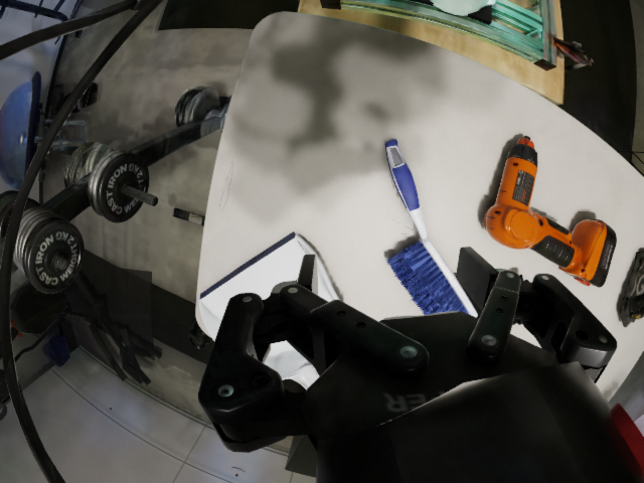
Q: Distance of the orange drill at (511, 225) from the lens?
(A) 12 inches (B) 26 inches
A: A
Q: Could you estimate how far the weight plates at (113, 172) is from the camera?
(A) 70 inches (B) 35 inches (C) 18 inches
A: C
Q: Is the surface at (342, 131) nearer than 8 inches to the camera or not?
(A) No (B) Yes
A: A
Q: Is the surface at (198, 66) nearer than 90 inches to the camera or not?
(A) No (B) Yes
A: B
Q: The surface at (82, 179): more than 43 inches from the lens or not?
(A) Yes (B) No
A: B
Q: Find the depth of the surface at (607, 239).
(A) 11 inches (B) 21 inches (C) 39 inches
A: A
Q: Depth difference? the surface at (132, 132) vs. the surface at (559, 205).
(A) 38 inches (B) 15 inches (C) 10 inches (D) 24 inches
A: A
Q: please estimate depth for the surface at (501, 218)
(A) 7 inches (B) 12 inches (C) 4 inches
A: B
